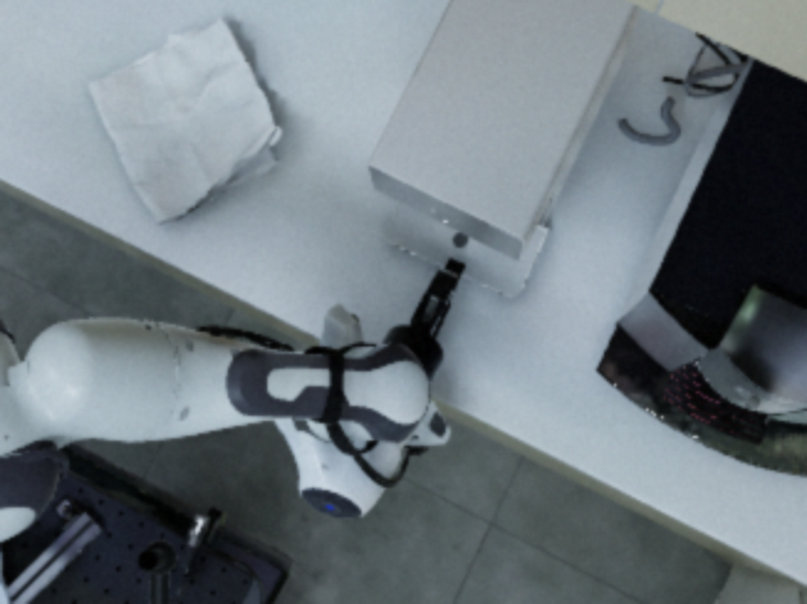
Q: Could a parallel gripper set to 0.35 m close around the white towel at [191, 112]?
A: Yes.
